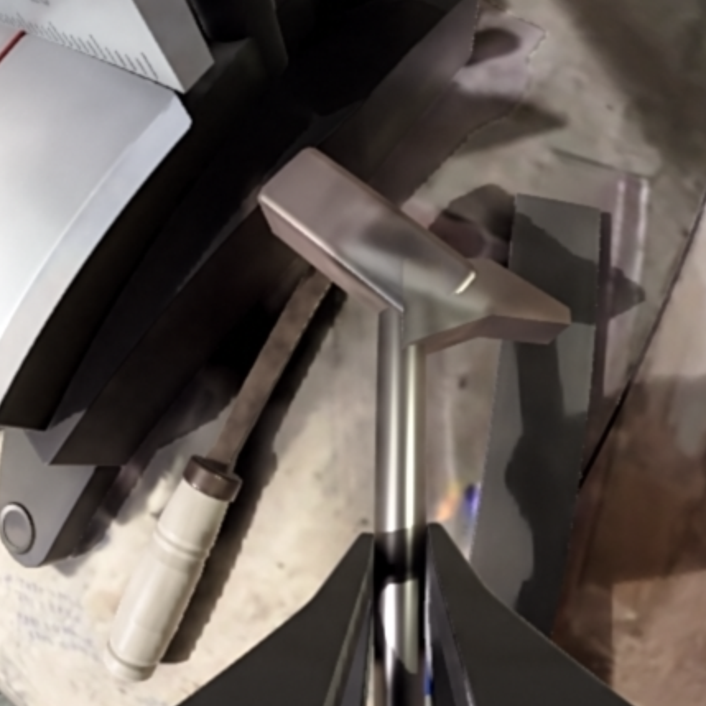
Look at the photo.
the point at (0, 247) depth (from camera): 11.5 centimetres
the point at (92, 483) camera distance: 17.2 centimetres
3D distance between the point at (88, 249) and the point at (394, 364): 8.7 centimetres
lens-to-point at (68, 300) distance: 12.7 centimetres
